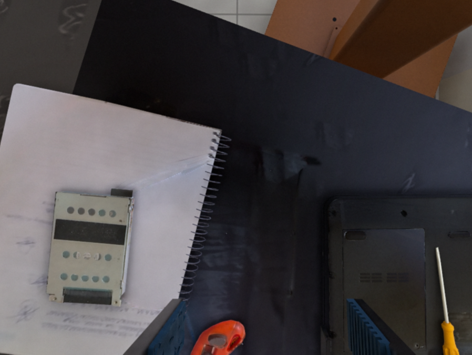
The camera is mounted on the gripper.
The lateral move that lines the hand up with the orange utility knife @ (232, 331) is 3.7 cm to the left.
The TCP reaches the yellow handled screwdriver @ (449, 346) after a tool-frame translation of 18.3 cm to the right, 8.4 cm down and 12.6 cm forward.
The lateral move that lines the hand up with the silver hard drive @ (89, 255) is 18.0 cm to the left.
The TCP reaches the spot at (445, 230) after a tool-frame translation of 19.0 cm to the right, 2.8 cm up and 12.3 cm forward.
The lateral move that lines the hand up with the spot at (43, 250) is 23.3 cm to the left.
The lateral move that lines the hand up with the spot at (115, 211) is 15.3 cm to the left.
